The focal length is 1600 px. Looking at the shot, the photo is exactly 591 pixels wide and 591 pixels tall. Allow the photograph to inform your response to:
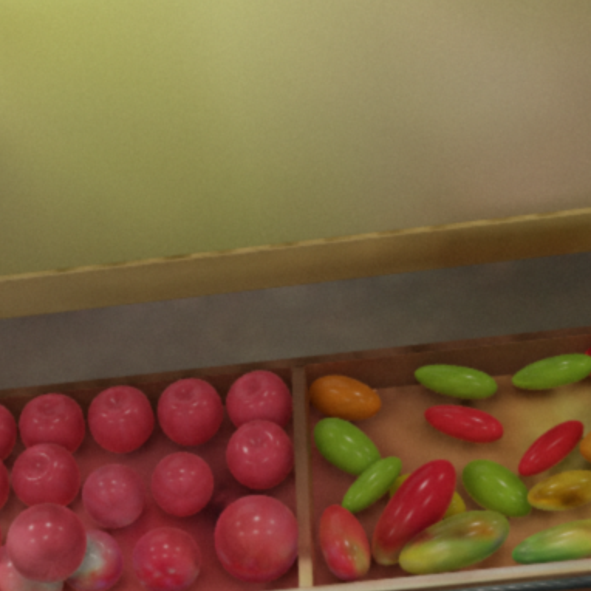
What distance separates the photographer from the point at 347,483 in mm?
1815

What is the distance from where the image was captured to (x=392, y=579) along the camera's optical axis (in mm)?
1644

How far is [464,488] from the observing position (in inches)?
69.38

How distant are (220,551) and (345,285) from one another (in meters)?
0.415

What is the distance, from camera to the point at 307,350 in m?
2.007

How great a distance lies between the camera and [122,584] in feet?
5.746

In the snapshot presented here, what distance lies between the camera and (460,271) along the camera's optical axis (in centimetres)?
194.7

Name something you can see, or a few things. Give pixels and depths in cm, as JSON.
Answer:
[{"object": "apple", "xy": [121, 430], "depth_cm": 184.3}]

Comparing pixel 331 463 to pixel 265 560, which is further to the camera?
pixel 331 463

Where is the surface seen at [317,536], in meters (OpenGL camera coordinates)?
(0.025, -0.265, -1.766)

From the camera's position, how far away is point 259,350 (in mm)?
2007

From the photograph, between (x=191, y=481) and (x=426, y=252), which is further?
(x=191, y=481)

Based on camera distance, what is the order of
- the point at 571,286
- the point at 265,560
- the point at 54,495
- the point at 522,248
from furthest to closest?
the point at 571,286
the point at 54,495
the point at 265,560
the point at 522,248

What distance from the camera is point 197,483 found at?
1.737 m

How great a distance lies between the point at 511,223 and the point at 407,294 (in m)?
0.443

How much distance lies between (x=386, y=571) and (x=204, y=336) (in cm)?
42.6

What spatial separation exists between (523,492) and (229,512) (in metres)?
0.317

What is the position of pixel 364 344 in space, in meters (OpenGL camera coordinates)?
(0.086, -0.061, -2.003)
